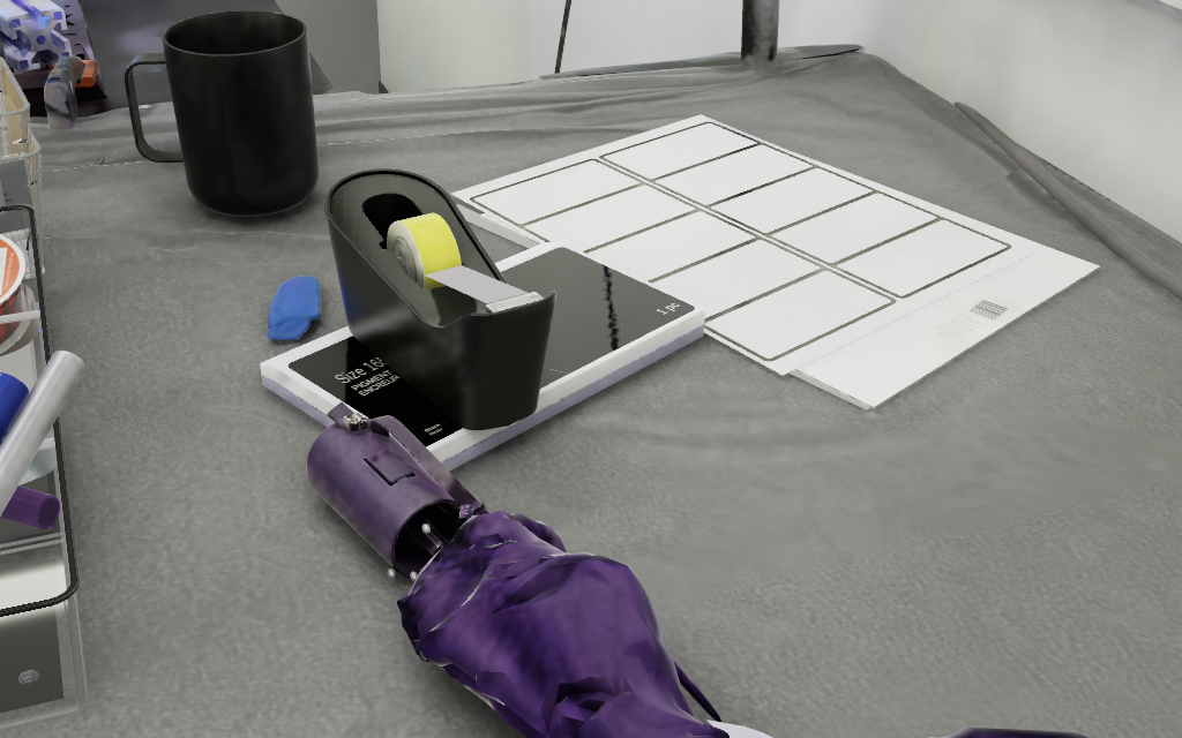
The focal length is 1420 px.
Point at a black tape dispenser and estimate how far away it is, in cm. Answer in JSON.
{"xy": [419, 330], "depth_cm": 63.1}
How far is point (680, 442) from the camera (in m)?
0.657
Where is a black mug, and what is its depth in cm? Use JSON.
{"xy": [245, 99], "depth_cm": 80.5}
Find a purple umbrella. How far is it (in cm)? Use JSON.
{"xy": [560, 644], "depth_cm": 46.3}
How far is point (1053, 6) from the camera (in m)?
0.919
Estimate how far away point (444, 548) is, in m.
0.525
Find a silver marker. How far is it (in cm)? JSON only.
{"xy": [16, 437], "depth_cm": 54.3}
